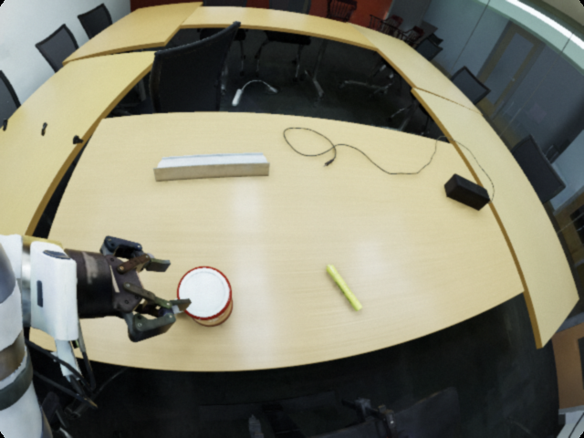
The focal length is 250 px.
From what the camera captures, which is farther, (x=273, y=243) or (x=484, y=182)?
(x=484, y=182)

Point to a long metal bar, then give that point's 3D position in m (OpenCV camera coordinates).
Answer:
[230, 168], at (-0.156, -0.128, 0.609)

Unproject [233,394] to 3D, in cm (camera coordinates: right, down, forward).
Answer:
(-26.8, 79.9, 91.5)

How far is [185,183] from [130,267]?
1.224ft

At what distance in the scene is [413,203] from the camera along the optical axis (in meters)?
0.717

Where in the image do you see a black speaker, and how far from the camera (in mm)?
[456,184], 722 mm

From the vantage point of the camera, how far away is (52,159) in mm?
529

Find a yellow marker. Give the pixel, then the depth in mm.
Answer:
(341, 282), 512 mm

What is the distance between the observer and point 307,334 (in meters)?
0.457

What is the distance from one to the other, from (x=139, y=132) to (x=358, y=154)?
2.357 ft

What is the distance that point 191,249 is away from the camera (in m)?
0.503

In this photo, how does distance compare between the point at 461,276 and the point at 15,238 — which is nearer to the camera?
the point at 15,238

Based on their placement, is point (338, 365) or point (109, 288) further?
point (338, 365)

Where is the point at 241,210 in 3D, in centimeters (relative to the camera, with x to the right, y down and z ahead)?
(-12.0, -2.1, 58.1)

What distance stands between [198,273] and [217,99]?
1.058m

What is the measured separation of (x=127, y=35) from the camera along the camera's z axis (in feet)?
3.622

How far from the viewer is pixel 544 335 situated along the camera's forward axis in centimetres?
53.4

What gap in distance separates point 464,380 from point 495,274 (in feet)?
3.426

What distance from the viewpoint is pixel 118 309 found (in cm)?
20.8

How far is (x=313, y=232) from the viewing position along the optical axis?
23.14 inches
